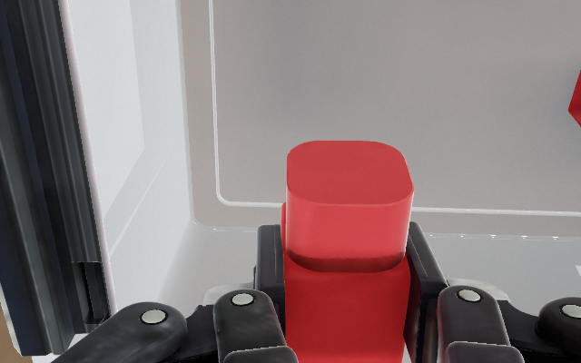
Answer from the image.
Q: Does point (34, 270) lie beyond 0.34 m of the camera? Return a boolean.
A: false
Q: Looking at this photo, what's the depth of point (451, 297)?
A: 0.122 m
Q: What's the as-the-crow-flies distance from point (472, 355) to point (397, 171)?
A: 0.056 m
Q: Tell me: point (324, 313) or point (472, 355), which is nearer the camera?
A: point (472, 355)
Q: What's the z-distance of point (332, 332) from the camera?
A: 0.152 m
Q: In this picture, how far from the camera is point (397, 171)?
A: 0.145 m
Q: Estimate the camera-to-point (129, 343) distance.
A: 0.108 m
